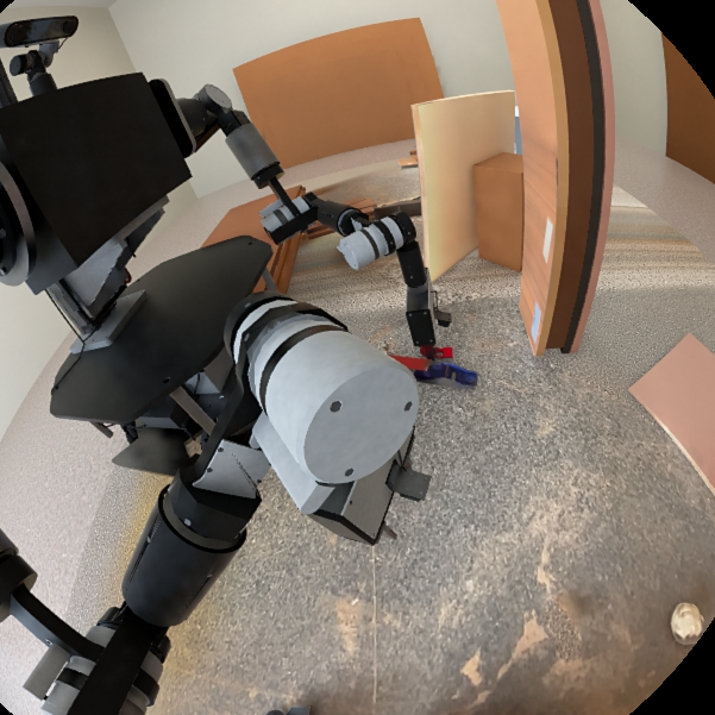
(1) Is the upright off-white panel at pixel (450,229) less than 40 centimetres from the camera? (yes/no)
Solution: no
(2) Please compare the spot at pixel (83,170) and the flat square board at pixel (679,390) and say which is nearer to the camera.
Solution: spot at pixel (83,170)
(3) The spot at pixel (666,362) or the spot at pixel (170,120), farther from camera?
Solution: spot at pixel (666,362)
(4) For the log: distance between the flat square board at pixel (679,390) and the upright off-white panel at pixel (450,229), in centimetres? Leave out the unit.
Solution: 72.1
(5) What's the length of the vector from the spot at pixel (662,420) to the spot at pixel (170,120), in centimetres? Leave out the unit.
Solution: 112.9
